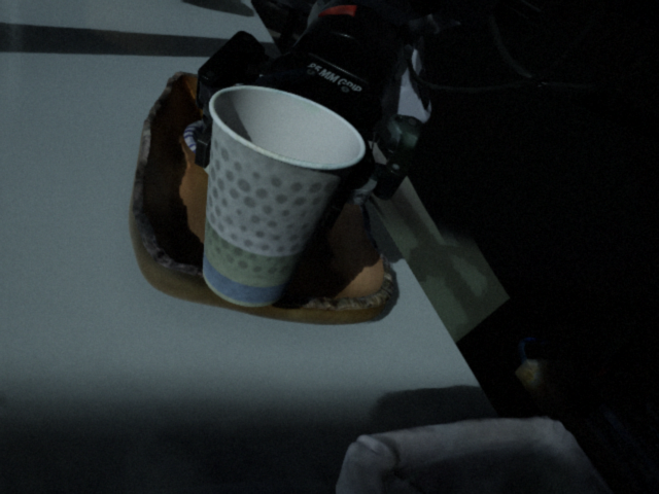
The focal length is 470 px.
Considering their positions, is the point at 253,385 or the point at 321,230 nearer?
the point at 253,385

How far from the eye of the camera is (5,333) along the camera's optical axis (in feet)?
1.053

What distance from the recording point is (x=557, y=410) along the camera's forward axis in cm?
57.8

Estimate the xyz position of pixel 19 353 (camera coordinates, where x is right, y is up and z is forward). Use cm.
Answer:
(-20.7, -7.1, 31.4)

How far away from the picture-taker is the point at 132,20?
0.971 meters

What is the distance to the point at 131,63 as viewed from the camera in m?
0.787

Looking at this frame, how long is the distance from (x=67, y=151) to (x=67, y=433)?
0.342m

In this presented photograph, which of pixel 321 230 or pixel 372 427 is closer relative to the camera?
pixel 372 427

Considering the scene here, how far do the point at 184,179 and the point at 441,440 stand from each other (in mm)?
393

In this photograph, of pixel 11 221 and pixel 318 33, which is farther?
pixel 11 221

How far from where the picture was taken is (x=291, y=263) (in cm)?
28.6

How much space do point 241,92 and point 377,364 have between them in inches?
11.00

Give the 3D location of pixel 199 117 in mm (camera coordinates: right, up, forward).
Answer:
(-187, 186, 677)

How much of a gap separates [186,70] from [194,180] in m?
0.422

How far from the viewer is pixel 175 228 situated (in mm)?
456

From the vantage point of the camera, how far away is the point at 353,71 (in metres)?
0.328

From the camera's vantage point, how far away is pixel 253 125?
29.4cm

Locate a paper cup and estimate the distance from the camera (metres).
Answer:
(263, 200), 0.243 metres
